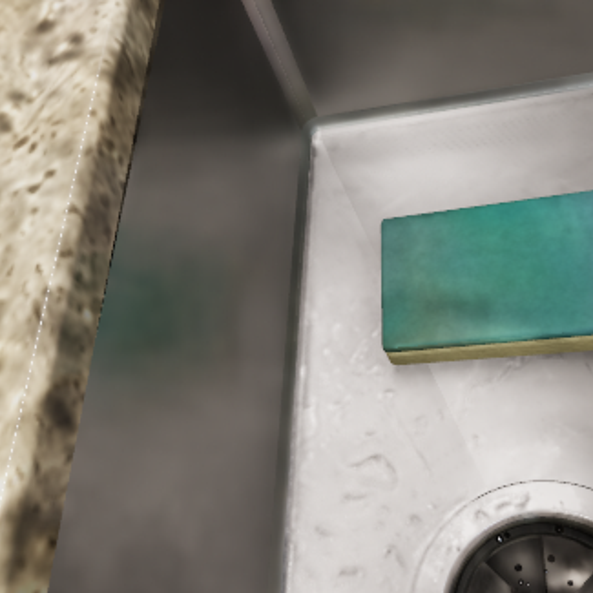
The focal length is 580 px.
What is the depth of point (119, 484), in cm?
15.3
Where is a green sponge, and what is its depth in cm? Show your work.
Pixel: (435, 278)
Endpoints: (497, 202), (517, 355)
Span in pixels = sqrt((517 - 497)^2 + (355 - 202)^2) = 154 px
True span ≈ 7.1 cm
Distance from the camera = focal length * true span / span in pixels = 580 * 7.1 / 154 = 26.7 cm
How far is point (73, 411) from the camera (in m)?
0.134
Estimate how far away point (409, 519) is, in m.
0.253
